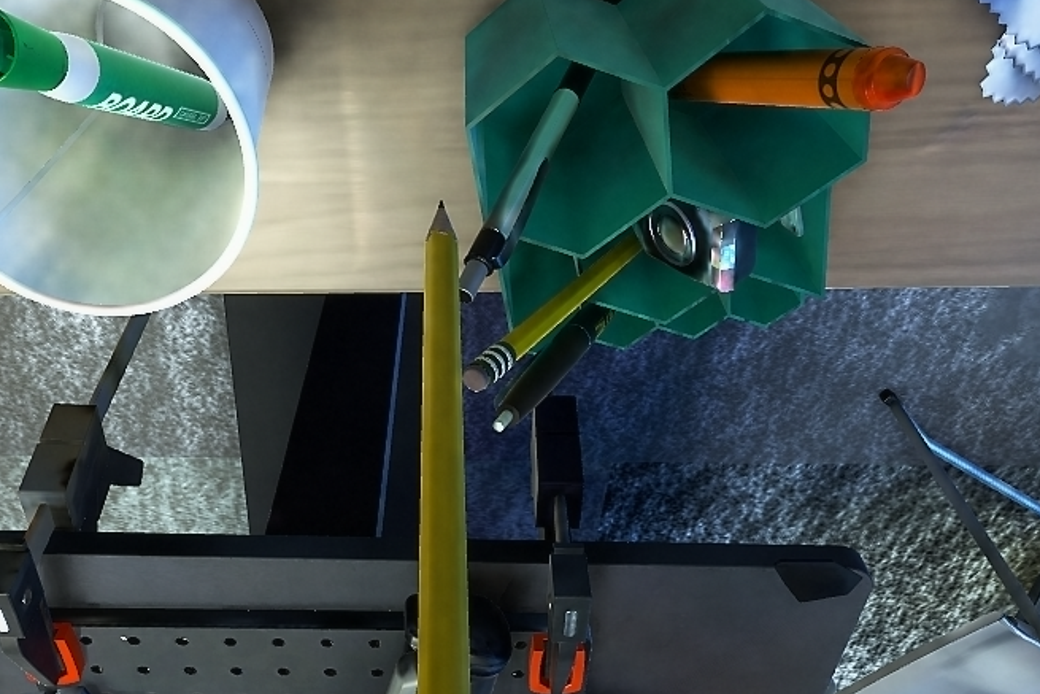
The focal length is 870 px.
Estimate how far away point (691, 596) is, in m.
0.450
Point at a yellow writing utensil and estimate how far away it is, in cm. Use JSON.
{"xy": [442, 291], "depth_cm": 17.9}
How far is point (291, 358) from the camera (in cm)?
123.7
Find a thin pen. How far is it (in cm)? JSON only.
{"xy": [515, 205], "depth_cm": 23.9}
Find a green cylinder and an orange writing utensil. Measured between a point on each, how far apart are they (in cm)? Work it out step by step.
Green cylinder: pixel (121, 86), depth: about 24.0 cm
Orange writing utensil: pixel (785, 78), depth: about 22.6 cm
Gap in the image plane: about 17.7 cm
Depth gap = 24.0 - 22.6 = 1.4 cm
Total distance = sqrt(gap in the image plane^2 + depth gap^2) = sqrt(17.7^2 + 1.4^2) = 17.8 cm
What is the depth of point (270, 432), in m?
1.317
